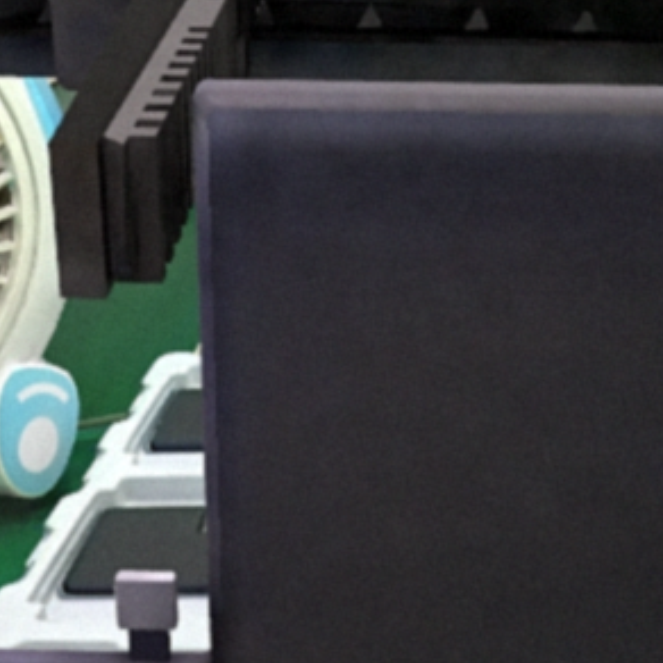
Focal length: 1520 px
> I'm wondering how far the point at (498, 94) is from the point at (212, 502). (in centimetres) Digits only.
3.6
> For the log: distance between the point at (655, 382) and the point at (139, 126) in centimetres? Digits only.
4.3
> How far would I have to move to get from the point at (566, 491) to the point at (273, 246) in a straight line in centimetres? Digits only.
2.8
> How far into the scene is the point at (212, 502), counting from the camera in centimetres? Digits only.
11.1
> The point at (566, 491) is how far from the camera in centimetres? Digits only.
10.9
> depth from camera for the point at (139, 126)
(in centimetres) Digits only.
11.7
